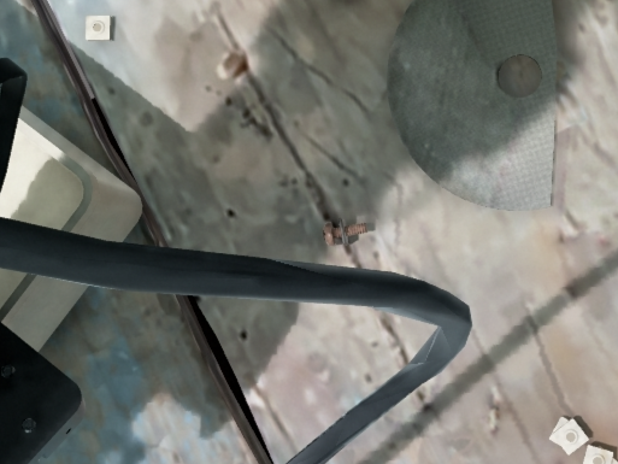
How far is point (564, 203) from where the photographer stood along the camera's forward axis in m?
0.390

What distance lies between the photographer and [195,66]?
41.4 cm

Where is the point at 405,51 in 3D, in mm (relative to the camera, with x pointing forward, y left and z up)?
(400, -36, 67)

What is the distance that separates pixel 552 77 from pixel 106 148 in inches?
6.73

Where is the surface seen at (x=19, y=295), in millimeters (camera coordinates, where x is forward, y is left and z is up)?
(353, 91, -20)

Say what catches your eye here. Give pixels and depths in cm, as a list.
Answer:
- grey half disc (452, 70): 39.7 cm

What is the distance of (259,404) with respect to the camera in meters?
0.402

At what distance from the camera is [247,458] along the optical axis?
0.401 m

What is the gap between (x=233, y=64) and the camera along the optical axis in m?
0.412

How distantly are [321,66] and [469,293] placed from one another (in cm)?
10.1

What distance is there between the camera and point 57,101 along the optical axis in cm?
42.2

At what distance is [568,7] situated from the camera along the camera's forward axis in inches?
15.53

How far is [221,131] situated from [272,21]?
46 millimetres

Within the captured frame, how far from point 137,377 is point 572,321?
161mm

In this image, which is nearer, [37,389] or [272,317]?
[37,389]

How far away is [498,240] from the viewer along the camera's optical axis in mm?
392

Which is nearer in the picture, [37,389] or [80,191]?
[37,389]
